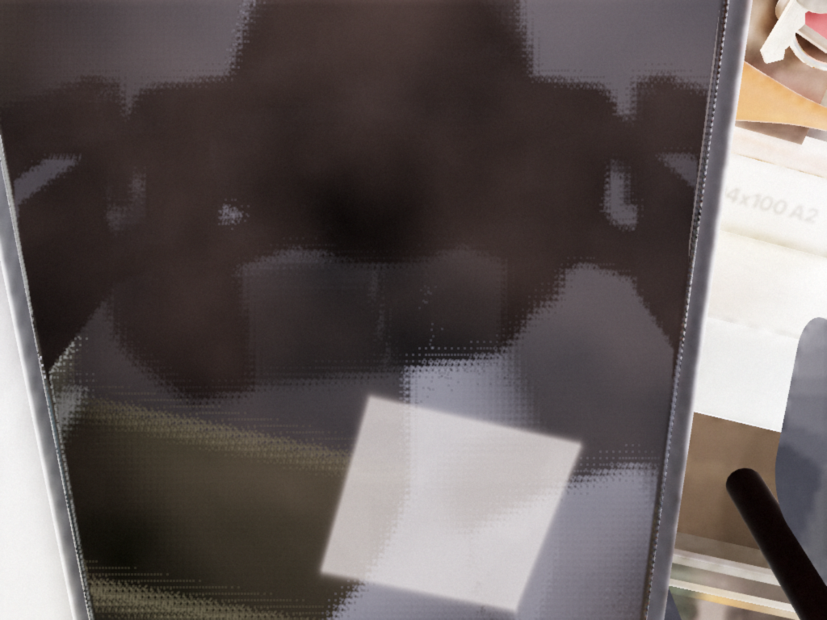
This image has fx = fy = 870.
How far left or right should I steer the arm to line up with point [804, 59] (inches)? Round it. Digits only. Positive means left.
-4
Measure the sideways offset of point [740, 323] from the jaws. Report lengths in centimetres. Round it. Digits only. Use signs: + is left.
-6
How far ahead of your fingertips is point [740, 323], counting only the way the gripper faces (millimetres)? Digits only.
58
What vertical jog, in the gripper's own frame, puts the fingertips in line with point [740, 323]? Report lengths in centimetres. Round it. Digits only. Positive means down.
2
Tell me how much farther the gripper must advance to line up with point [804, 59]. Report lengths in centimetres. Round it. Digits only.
17
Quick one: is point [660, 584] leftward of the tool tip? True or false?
False
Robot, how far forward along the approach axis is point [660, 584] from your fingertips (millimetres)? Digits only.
6
